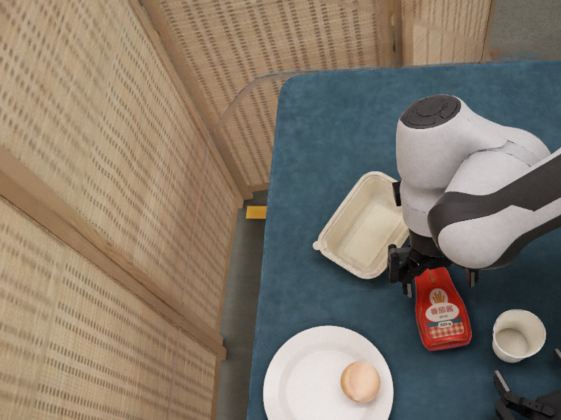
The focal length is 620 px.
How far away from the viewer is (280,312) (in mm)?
1065

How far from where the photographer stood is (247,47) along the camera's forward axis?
138.5cm

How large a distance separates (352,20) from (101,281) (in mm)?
752

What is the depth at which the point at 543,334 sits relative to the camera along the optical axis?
89.9cm

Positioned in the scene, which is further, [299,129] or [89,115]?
[299,129]

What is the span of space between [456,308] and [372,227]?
208 mm

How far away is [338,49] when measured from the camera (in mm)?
1415

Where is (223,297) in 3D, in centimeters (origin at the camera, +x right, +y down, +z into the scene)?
(-17.0, 26.0, 183.3)

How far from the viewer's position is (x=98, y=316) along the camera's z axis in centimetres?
108.1

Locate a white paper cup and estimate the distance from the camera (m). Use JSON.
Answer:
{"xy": [518, 337], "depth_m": 0.972}

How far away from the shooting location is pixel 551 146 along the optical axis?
1108mm

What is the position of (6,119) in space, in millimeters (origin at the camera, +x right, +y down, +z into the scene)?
(-372, -123, 841)

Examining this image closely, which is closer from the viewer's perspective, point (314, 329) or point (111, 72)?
point (314, 329)

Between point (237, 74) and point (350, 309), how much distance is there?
681 millimetres

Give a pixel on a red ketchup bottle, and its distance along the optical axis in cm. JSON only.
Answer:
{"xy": [433, 295], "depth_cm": 98.4}

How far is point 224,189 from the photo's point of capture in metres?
1.836

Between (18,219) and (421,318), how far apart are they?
619mm

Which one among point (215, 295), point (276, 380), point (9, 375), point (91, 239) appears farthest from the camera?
point (215, 295)

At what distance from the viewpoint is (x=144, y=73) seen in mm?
1269
